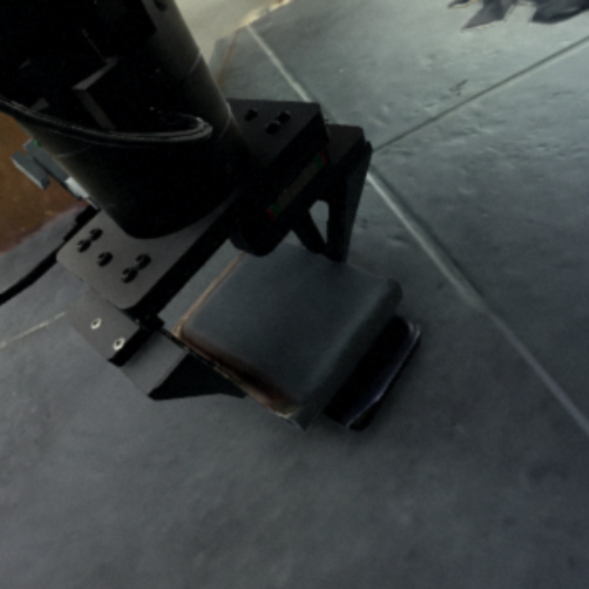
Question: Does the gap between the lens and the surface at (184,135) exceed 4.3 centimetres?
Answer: yes

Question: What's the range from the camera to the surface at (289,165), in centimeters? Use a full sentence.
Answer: The camera sees the surface at (289,165) at a depth of 14.4 centimetres.

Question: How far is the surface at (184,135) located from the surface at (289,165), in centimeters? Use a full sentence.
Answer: The segment joining the surface at (184,135) and the surface at (289,165) has a length of 6.0 centimetres.

